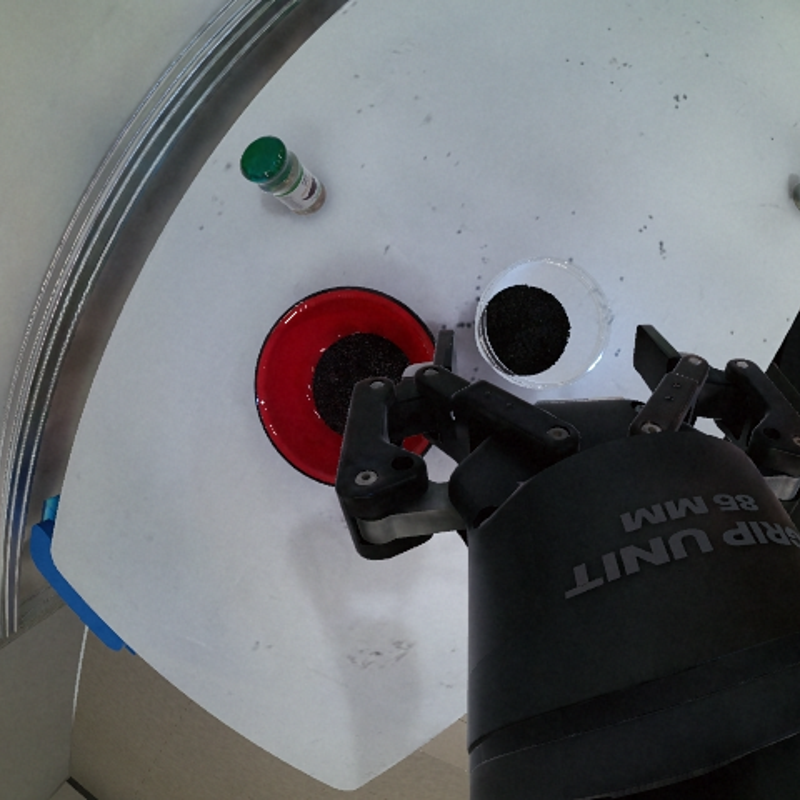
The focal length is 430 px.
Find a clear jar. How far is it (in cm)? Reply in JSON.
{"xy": [592, 335], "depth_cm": 22.5}
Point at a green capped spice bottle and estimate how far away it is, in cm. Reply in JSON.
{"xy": [300, 197], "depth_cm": 32.4}
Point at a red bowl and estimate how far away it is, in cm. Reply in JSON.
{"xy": [312, 322], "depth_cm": 34.2}
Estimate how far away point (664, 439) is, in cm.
7.2
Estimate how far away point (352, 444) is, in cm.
11.8
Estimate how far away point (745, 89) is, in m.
0.318
